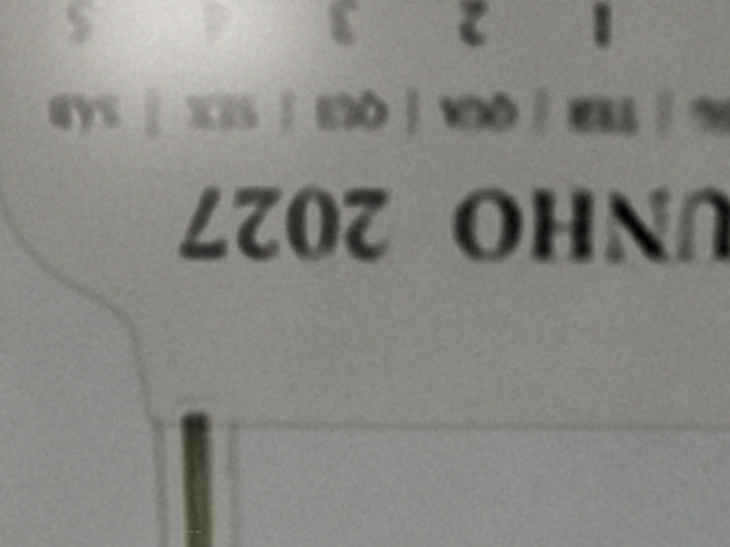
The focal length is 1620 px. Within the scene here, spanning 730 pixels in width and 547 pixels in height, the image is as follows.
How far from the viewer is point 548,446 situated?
0.401 feet

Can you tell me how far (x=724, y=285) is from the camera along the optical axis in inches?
4.70

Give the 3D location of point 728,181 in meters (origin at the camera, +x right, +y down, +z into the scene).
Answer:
(0.027, -0.007, 0.118)

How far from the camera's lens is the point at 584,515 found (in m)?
0.123

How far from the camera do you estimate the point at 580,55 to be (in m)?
0.117

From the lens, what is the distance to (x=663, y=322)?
0.394 ft

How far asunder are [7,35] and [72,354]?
24 mm

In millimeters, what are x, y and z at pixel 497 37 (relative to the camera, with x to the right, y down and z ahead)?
(10, -17, 117)

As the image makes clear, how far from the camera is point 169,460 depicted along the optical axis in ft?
0.404

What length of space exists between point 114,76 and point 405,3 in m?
0.022

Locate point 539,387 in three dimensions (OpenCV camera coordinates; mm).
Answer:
(13, 9, 121)

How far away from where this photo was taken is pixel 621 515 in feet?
0.403

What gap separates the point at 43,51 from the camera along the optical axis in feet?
0.387

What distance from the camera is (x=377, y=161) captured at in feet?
0.389
